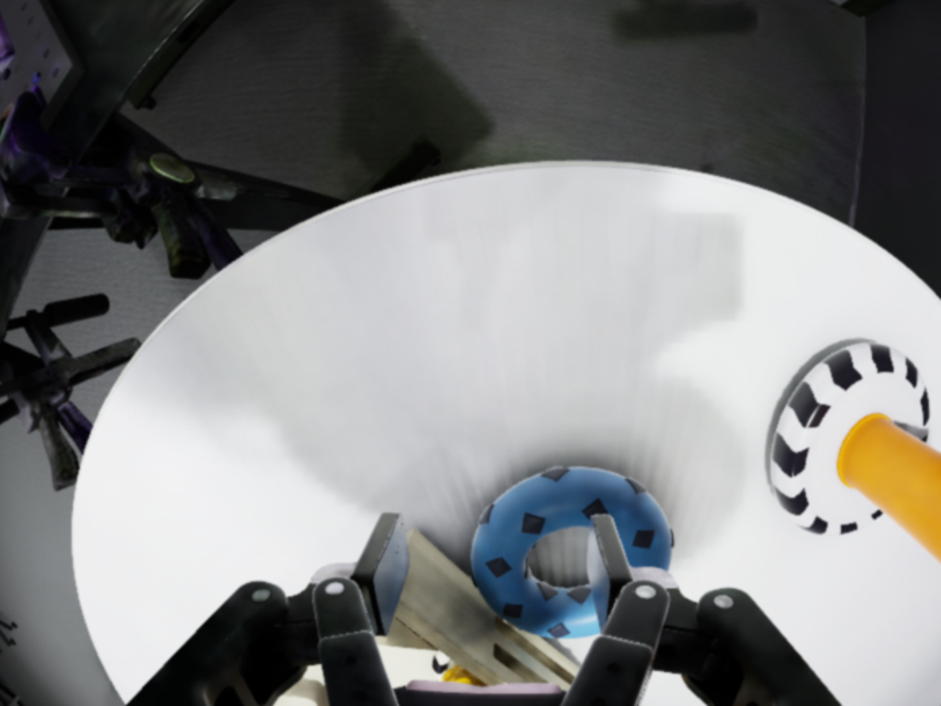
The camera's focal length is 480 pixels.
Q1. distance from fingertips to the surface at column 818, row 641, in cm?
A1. 27.9 cm

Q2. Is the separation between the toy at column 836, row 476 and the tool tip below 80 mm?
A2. No

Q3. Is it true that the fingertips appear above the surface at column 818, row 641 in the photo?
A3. Yes

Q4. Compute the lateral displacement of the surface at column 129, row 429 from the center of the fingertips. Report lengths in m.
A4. Left: 0.220 m

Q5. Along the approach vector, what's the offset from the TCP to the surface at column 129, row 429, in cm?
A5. 6.8 cm

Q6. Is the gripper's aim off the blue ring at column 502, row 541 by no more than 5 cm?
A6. Yes

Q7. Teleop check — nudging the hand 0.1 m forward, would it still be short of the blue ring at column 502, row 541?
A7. No

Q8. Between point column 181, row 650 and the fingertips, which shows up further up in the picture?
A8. The fingertips

